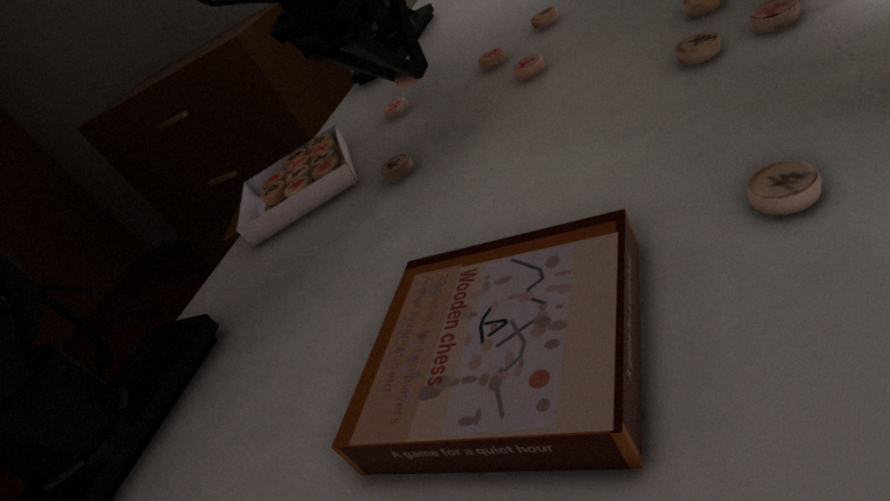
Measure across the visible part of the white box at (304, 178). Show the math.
Actual size ≈ 11.8 cm
Opposite edges: (237, 221), (348, 151)
Size in pixels = √((348 - 237)² + (221 - 151)²) = 131 px
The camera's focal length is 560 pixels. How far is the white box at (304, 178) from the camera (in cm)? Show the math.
Depth = focal length × actual size / size in pixels = 560 × 11.8 / 131 = 50.4 cm
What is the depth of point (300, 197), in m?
0.48
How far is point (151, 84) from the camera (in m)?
1.91
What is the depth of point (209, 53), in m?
1.76
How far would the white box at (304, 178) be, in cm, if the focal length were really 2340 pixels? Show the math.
Depth = focal length × actual size / size in pixels = 2340 × 11.8 / 131 = 210.8 cm
